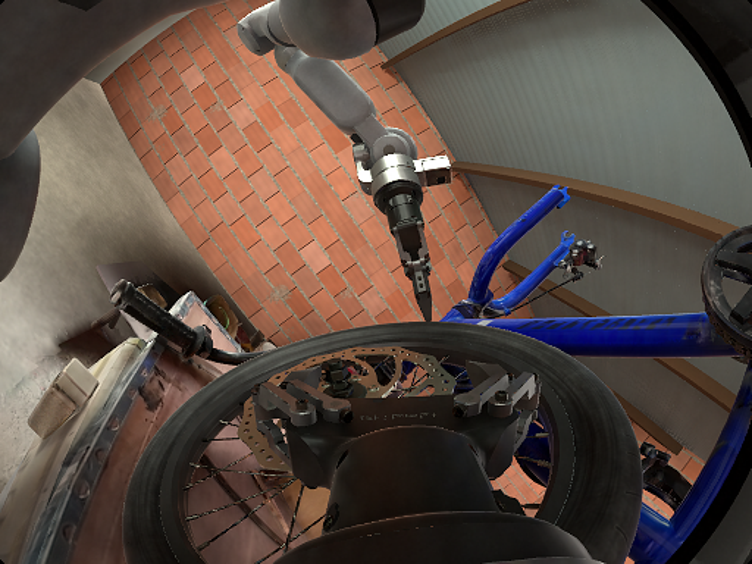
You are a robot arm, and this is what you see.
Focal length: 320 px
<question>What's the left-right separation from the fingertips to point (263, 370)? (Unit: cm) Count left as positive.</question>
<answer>14.1</answer>
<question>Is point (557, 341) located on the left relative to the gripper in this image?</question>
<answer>no</answer>
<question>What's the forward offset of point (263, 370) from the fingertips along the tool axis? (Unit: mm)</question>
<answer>105</answer>
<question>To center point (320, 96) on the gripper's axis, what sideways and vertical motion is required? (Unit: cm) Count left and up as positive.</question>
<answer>10.3, 34.2</answer>
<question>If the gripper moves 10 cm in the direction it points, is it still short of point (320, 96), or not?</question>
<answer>yes</answer>
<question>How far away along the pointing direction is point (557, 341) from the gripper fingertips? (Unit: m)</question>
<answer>0.064</answer>
